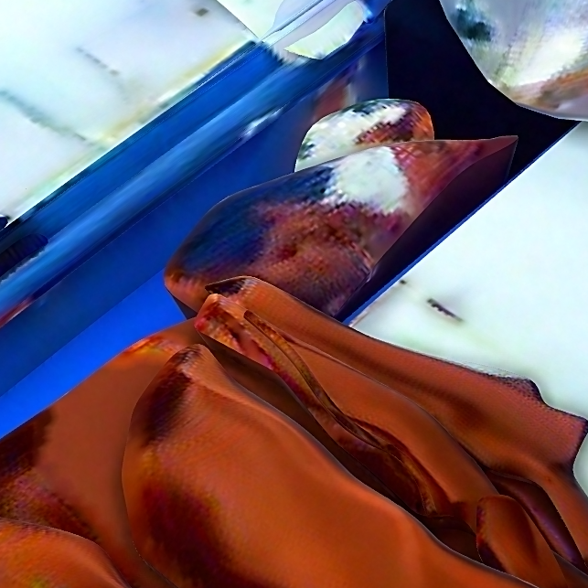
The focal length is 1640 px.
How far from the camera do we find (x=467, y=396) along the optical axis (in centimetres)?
92.3

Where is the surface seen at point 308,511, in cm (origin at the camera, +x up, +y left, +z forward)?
(-10.8, -0.7, 81.6)

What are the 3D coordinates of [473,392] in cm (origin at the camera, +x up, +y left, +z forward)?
(-5.5, -10.0, 92.8)

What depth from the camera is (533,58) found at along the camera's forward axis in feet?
3.54

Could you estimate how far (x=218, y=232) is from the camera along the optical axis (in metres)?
1.06

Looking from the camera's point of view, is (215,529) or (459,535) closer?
(215,529)

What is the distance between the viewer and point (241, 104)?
1.18 metres

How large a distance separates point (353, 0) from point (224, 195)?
0.17 meters

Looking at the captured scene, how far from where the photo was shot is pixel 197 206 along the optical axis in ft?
3.99

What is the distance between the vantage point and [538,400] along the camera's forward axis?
0.94 m

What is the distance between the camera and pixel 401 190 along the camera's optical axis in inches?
41.37

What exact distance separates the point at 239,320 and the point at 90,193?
22.5 centimetres

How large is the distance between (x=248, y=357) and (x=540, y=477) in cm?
17.3

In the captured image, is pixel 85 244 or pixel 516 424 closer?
pixel 516 424

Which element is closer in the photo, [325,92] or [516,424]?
[516,424]

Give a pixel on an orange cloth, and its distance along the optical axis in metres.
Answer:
[442,430], 0.898 metres

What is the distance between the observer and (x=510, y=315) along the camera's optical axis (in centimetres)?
99.8

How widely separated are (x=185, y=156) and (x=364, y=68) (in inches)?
8.07
